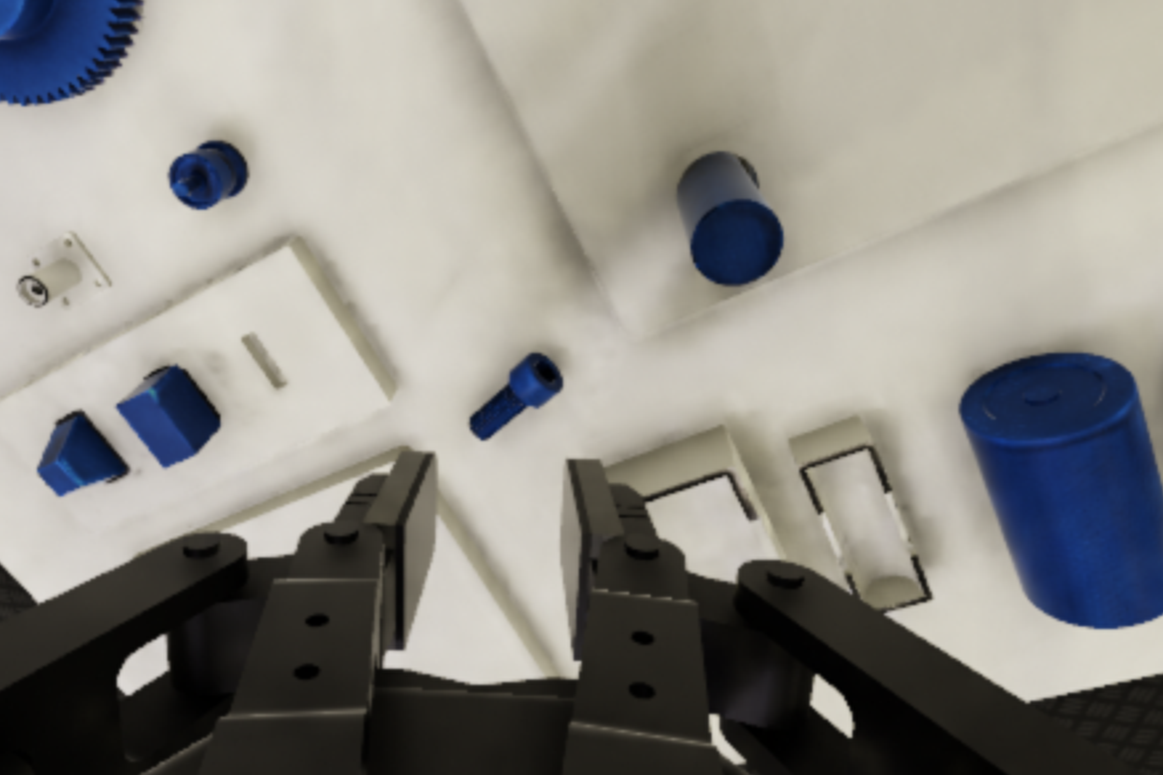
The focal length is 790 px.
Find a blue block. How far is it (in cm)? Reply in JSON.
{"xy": [179, 428], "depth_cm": 20.7}
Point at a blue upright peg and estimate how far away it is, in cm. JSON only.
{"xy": [739, 213], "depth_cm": 13.6}
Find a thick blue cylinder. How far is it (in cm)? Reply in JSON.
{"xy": [1103, 521], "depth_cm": 17.1}
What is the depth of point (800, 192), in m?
0.167
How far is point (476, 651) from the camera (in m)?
0.250
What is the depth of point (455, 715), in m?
0.079
